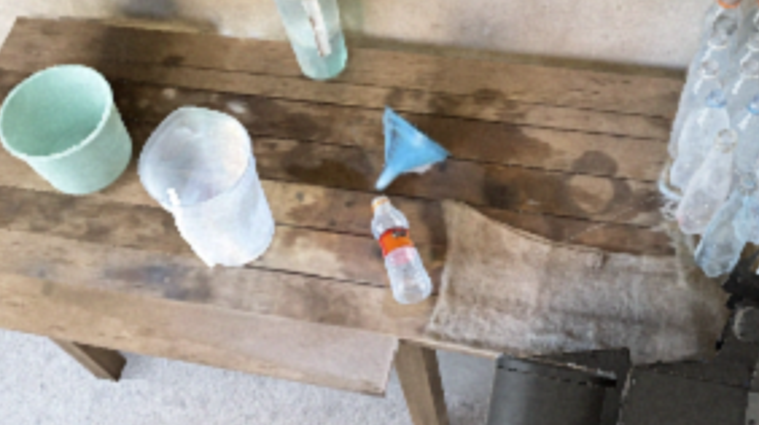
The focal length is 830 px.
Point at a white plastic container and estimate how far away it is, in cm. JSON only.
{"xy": [187, 165], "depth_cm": 144.2}
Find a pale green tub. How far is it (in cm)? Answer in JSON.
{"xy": [44, 125], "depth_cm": 162.4}
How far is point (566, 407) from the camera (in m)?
0.772
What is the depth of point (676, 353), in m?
1.338
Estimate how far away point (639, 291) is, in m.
1.390
